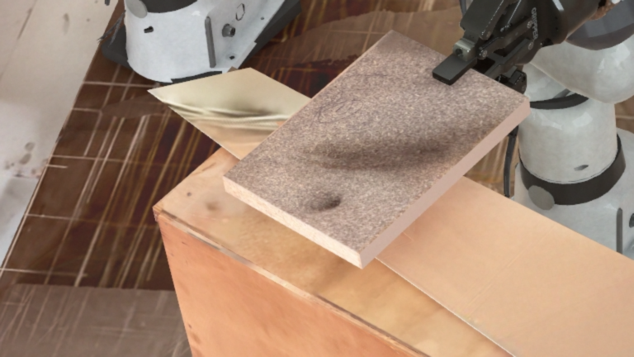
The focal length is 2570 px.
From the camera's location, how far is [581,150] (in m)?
2.82

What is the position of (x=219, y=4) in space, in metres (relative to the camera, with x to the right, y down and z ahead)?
(-0.123, -0.218, 3.226)

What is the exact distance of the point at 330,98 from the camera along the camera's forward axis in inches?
88.19

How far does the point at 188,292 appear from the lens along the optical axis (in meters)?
2.30

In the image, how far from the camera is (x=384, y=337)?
2114 millimetres

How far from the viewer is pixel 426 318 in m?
2.12

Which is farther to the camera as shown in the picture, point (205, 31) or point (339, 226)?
point (205, 31)

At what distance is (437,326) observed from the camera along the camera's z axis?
211.4cm

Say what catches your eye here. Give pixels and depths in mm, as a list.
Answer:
- speckled rectangular board (373,129): 2206 mm

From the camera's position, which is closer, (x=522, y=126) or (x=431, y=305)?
(x=431, y=305)

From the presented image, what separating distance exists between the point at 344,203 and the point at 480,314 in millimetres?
148

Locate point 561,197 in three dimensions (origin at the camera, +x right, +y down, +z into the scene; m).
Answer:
(0.273, 0.021, 2.868)

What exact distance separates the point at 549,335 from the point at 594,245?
105mm

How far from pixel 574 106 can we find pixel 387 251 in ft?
2.22

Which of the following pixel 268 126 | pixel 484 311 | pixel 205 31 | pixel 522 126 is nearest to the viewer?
pixel 484 311

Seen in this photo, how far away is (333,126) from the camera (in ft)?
7.27

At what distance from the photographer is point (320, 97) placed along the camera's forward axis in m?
2.24

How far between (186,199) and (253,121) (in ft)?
0.35
